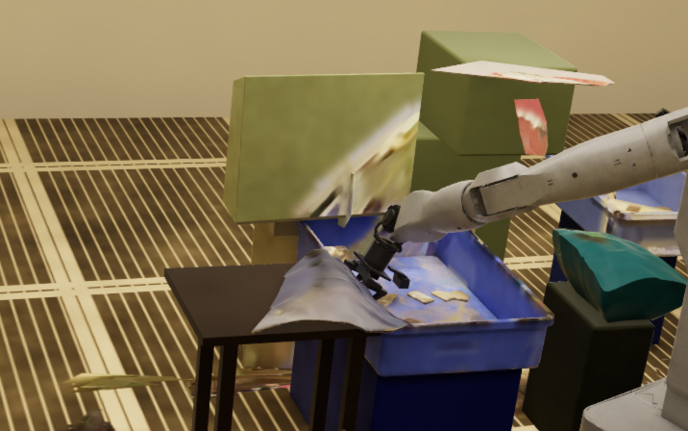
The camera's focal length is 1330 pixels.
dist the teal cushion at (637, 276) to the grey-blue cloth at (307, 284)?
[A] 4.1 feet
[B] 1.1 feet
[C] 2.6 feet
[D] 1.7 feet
C
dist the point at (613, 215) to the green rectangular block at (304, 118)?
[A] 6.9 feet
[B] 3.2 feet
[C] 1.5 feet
B
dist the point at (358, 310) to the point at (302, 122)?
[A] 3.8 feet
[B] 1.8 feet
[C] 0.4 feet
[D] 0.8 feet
B
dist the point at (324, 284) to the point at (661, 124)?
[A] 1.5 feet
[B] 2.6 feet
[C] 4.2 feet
B
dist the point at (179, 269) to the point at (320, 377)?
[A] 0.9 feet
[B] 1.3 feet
B
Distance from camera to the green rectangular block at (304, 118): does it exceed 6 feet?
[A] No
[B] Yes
B
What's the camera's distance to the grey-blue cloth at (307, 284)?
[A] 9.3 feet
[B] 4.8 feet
A
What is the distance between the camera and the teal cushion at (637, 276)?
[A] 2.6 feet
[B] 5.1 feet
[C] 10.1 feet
C
